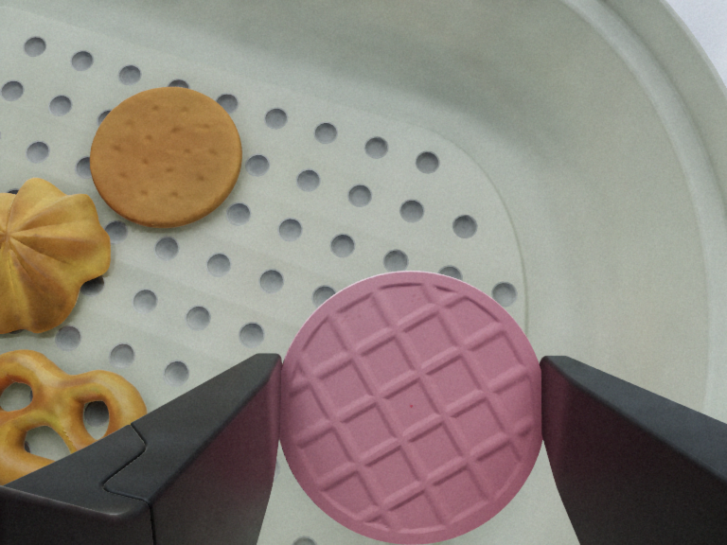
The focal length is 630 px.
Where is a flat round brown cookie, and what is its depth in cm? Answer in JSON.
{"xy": [183, 180], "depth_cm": 18.1}
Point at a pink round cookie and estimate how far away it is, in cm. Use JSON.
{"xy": [375, 394], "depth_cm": 10.3}
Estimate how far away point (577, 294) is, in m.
0.178
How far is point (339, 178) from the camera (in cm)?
18.7
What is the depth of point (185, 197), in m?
0.179
